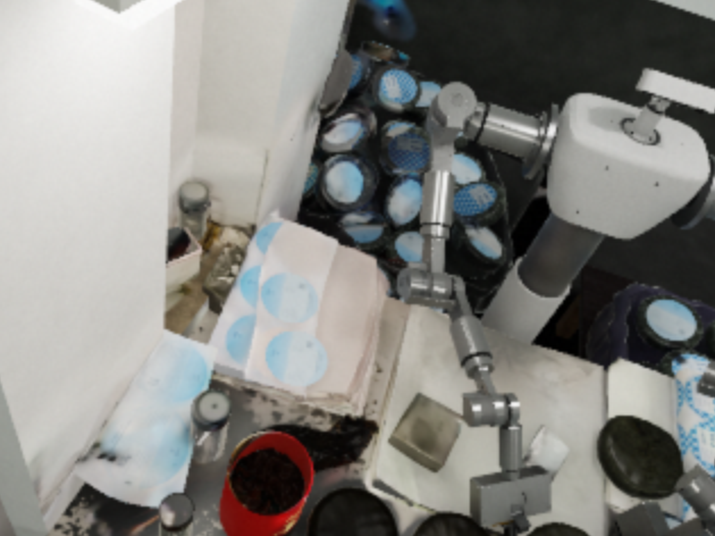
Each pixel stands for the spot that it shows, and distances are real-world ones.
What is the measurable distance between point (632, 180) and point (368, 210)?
116.1 centimetres

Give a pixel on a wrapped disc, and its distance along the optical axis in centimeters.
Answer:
(377,232), 231.1 centimeters

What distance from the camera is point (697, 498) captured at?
124.6 cm

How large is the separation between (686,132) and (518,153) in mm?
369

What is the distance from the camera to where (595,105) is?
148.9 cm

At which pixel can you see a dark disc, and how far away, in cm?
(627, 464), 162.4 cm

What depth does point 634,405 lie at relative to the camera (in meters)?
1.81

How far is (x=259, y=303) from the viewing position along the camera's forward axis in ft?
5.55

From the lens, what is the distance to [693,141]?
1.48m

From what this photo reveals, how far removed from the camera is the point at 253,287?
1731 mm

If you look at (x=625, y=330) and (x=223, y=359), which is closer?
(x=223, y=359)

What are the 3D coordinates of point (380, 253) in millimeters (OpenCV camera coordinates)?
(77, -53, 2336)

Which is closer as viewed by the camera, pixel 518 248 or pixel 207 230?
pixel 207 230

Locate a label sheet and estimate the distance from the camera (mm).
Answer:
[234, 359], 1592 mm

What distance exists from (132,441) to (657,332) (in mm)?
1598

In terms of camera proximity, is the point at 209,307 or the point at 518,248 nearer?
the point at 209,307

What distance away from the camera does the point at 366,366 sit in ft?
5.36

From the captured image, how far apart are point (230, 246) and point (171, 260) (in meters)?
0.18

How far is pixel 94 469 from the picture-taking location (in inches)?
52.19

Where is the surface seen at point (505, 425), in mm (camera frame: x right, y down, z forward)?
(299, 318, 1413)
